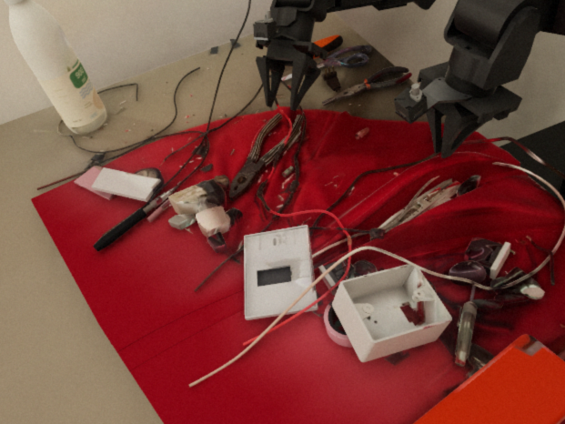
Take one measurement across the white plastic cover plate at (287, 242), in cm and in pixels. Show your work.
Physical size ≈ 9.1 cm
Edge pixels: (243, 276), (313, 268)
Size in the image = √((313 − 243)² + (276 − 268)²) = 70 px
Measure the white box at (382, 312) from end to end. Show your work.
Physical size ≈ 10.7 cm
Edge pixels: (342, 325), (437, 296)
Size in the image = √((437 − 342)² + (325 − 296)²) = 99 px
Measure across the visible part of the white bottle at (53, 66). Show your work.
Physical size ≈ 8.6 cm
Edge pixels: (35, 77), (76, 54)
Size in the image = √((76 − 35)² + (77 − 54)²) = 47 px
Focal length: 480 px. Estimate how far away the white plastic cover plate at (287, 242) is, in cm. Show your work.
Depth = focal length × physical size / size in the image = 480 × 9.1 / 70 = 62.4 cm
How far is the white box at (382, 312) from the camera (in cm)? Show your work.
Depth = focal length × physical size / size in the image = 480 × 10.7 / 99 = 51.9 cm
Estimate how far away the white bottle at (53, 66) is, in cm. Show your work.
Depth = focal length × physical size / size in the image = 480 × 8.6 / 47 = 87.8 cm
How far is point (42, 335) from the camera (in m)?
0.665
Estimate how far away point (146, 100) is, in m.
1.036
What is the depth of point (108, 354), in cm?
62.0
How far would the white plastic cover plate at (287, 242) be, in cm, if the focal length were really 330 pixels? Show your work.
Depth = focal length × physical size / size in the image = 330 × 9.1 / 70 = 42.9 cm
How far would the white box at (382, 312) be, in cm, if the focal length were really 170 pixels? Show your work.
Depth = focal length × physical size / size in the image = 170 × 10.7 / 99 = 18.4 cm
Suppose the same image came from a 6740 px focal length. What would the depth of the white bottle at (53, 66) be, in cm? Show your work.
Depth = focal length × physical size / size in the image = 6740 × 8.6 / 47 = 1233.3 cm
